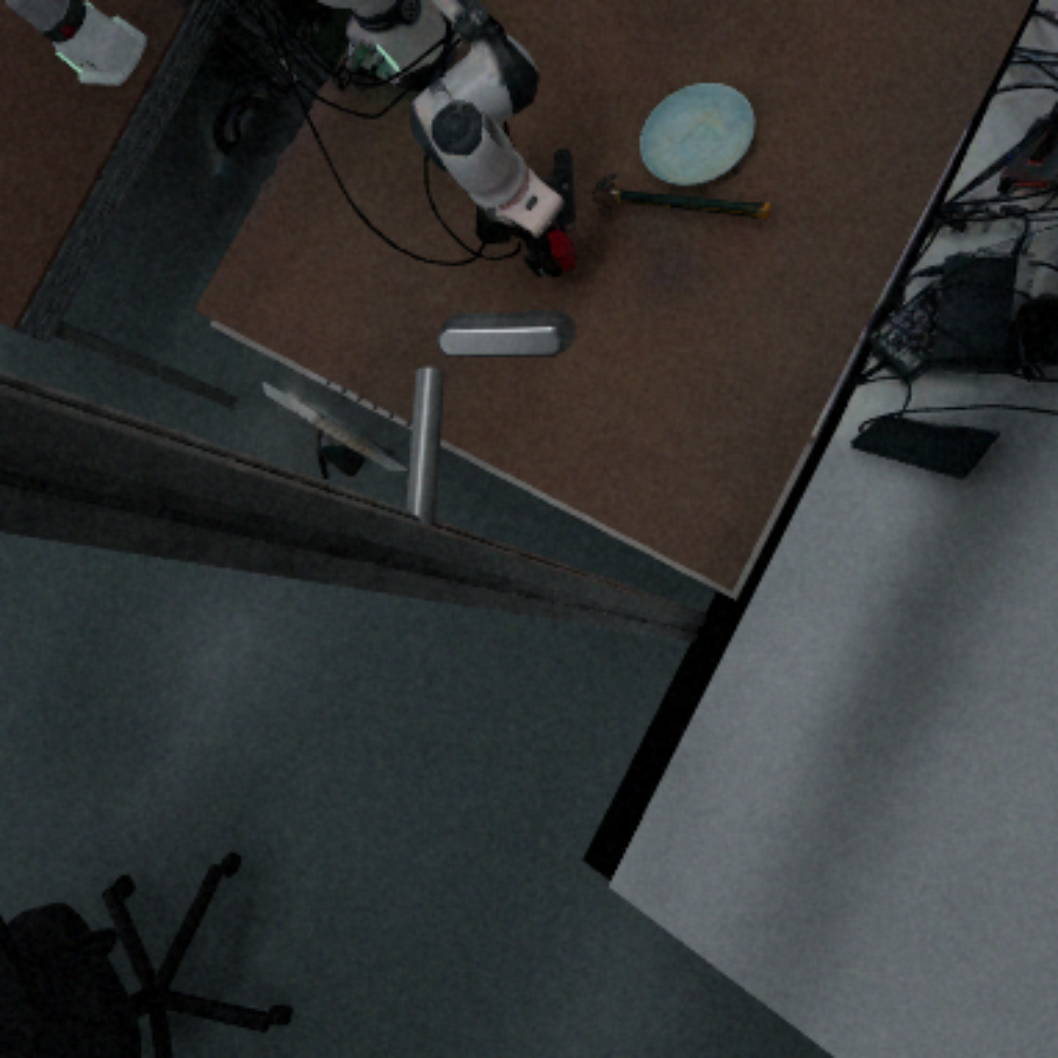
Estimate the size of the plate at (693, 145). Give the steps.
Actual span ≈ 18.0 cm
Edges: (656, 174), (739, 91)
Span in the image = √((739 − 656)² + (174 − 91)²) = 117 px
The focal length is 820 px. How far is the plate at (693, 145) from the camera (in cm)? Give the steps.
Distance from the camera = focal length × actual span / span in the image = 820 × 18.0 / 117 = 126.2 cm
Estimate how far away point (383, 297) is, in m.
1.508
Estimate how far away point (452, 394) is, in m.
1.397
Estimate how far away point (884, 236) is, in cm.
118.6
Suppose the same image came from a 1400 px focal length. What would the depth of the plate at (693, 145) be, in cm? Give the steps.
Distance from the camera = focal length × actual span / span in the image = 1400 × 18.0 / 117 = 215.4 cm
